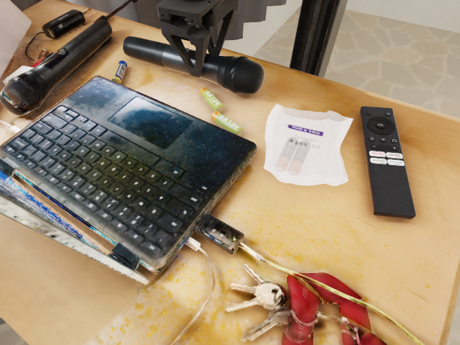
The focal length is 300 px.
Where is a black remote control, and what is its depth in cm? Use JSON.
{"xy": [384, 156], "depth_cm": 36.2}
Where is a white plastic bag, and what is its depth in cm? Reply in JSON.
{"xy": [312, 153], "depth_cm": 36.4}
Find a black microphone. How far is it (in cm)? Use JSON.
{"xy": [217, 70], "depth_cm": 44.1}
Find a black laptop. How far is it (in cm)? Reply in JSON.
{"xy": [136, 169], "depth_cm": 37.5}
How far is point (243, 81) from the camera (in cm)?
42.6
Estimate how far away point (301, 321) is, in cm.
27.5
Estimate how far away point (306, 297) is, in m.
0.281
